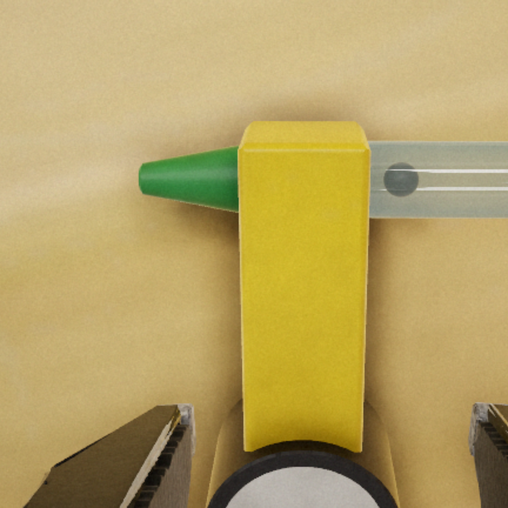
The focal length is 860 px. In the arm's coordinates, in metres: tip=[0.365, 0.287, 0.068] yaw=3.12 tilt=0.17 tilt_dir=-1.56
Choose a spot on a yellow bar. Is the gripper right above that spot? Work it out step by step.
Yellow bar: at (342, 459)
Spot straight below the gripper: (329, 373)
Error right in the image ≈ 0.001 m
Error up in the image ≈ -0.009 m
Image right, in the arm's axes = (cos(yaw), sin(yaw)) = (cos(3.12), sin(3.12)) = (-1.000, 0.022)
Image up, in the arm's axes = (-sin(yaw), cos(yaw)) = (-0.022, -1.000)
Move = error right · image right + error up · image up = 0.001 · (-1.000, 0.022) + (-0.009) · (-0.022, -1.000) = (-0.001, 0.009) m
Target = tip + move = (0.365, 0.287) + (-0.001, 0.009) = (0.364, 0.296) m
Length of the move = √((-0.001)² + 0.009²) = 0.009 m
Lined up (within 0.02 m)? 0.009 < 0.02, so yes
